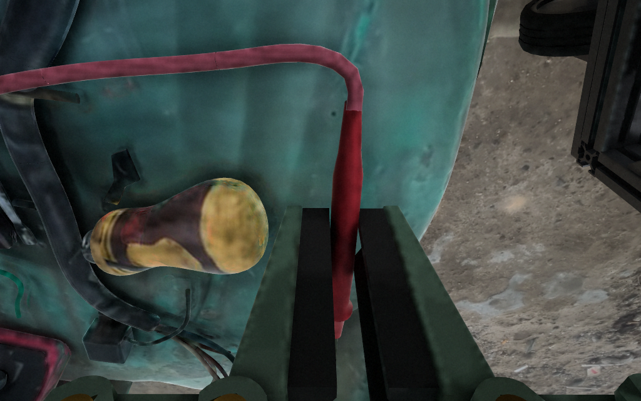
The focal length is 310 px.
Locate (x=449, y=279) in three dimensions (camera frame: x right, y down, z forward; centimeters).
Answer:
(33.9, 20.6, 82.7)

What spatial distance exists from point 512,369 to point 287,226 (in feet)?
4.556

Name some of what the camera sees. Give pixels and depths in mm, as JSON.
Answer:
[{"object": "small dark component", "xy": [100, 346], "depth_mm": 173}]

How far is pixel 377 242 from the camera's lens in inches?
3.00

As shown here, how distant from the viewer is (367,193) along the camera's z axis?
0.127m

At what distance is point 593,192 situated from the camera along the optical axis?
65.8cm

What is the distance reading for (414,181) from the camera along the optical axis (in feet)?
0.403

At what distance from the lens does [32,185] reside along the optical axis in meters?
0.113

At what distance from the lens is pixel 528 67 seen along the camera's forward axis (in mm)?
518

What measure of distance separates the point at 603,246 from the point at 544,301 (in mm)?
211

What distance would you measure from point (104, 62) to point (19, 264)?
0.147m

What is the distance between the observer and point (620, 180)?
288 mm

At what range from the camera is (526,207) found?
683 mm

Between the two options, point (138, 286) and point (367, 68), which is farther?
point (138, 286)

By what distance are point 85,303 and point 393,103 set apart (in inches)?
7.44

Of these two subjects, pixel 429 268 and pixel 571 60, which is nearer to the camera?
pixel 429 268

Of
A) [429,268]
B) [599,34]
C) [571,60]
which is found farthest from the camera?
[571,60]

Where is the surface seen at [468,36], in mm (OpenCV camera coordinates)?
(44, -48, 93)
